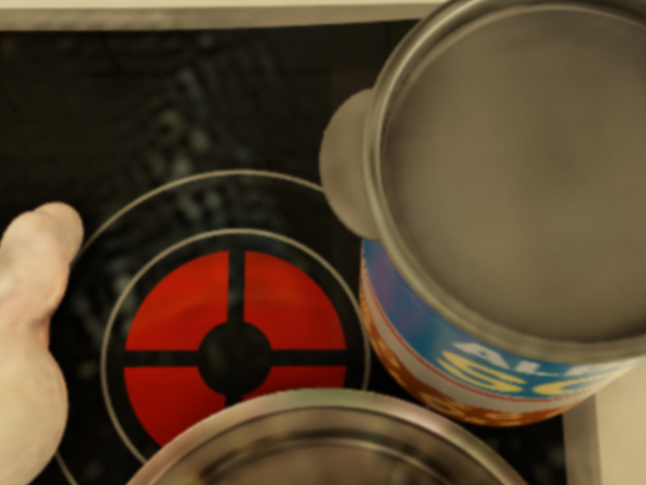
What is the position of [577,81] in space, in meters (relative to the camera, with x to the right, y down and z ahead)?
(0.041, -0.026, 0.157)

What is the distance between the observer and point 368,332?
0.711 ft

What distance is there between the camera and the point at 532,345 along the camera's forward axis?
138 mm

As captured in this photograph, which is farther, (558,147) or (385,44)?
(385,44)

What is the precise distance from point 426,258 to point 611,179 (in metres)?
0.032

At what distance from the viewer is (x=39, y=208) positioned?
0.730 feet

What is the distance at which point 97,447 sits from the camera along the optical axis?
0.214 m

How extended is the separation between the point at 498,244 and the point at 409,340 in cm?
3.4

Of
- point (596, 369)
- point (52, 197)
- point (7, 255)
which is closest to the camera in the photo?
point (596, 369)

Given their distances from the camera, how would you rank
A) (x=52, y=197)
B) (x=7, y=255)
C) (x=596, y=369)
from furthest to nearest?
(x=52, y=197) > (x=7, y=255) > (x=596, y=369)

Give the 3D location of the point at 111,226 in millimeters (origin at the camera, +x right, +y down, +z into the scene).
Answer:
(-51, -4, 230)

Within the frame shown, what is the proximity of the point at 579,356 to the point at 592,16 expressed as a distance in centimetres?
5.8

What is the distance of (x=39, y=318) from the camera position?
0.208 m

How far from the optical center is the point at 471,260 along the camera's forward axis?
148mm

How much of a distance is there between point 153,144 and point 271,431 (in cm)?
7.8

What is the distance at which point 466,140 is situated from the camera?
154mm

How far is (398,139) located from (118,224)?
9.8 centimetres

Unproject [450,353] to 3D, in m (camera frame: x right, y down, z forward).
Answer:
(0.021, 0.019, 0.162)

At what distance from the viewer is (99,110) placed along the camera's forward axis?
240mm

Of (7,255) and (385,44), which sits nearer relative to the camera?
(7,255)

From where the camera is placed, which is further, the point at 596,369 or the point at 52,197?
the point at 52,197

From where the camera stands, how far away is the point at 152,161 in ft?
0.772

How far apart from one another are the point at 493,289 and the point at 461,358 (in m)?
0.019
